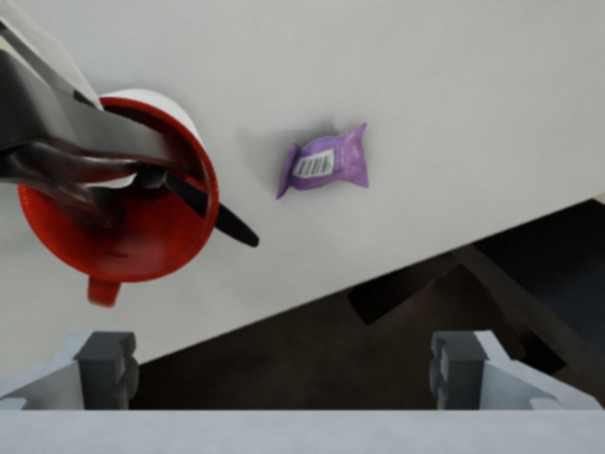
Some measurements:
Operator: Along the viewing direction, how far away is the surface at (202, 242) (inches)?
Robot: 11.3 inches
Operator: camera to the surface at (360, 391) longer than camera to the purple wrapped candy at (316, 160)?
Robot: Yes
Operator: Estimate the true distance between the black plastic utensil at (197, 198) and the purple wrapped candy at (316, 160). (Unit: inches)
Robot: 4.1 inches
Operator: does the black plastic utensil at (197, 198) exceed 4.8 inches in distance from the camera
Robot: Yes
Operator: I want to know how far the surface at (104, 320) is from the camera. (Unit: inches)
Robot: 16.3 inches
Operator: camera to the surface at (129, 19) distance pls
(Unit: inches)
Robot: 13.8 inches
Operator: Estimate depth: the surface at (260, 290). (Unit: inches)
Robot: 16.8 inches
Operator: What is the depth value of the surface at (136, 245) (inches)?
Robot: 12.6 inches
